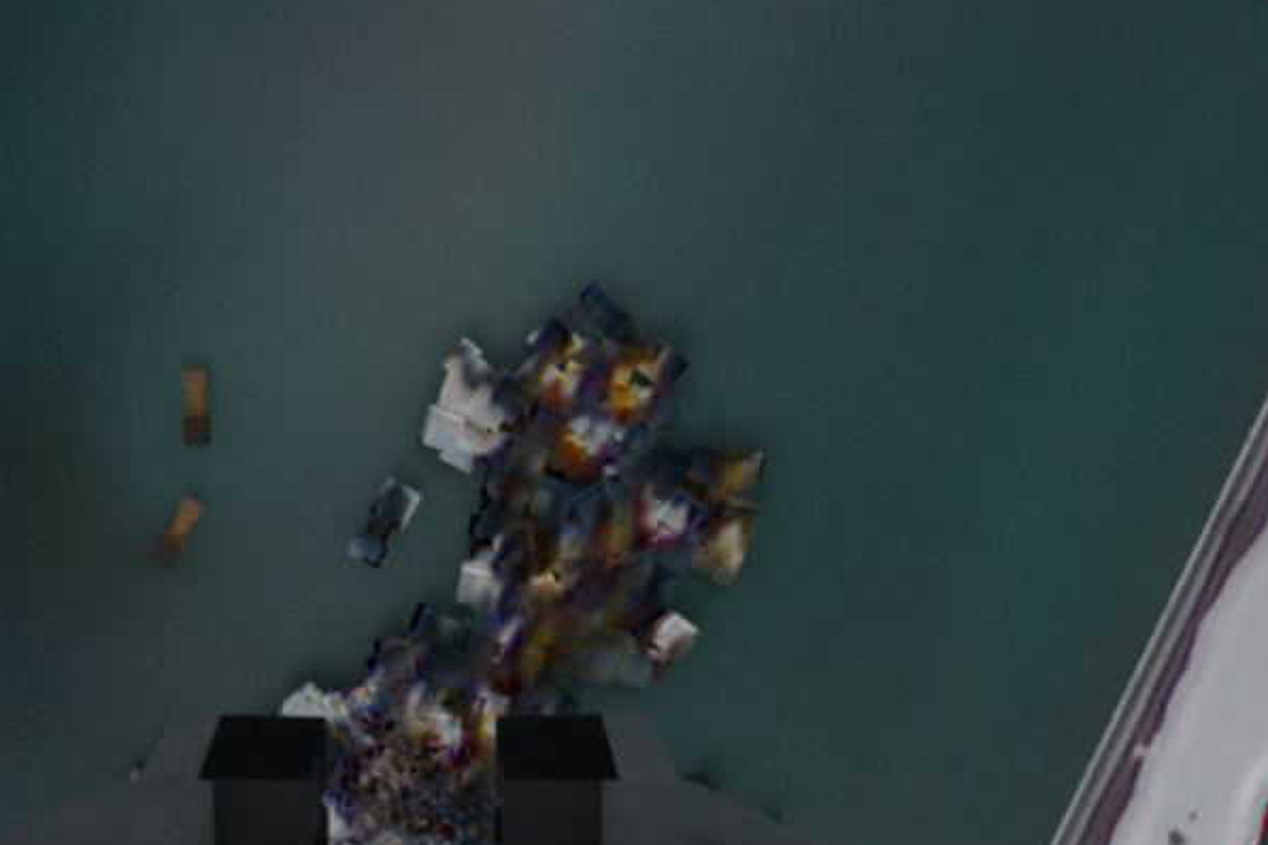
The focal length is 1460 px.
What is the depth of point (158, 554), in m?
0.33
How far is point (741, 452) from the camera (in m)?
0.33
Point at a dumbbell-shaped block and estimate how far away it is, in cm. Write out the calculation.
Position in the image: (369, 548)
Edges: (363, 561), (405, 485)
Span in the image = √((405 - 363)² + (561 - 485)²) = 87 px
Actual span ≈ 2.1 cm
Depth = focal length · actual span / span in the image = 1460 · 2.1 / 87 = 35.2 cm
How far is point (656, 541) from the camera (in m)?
0.33
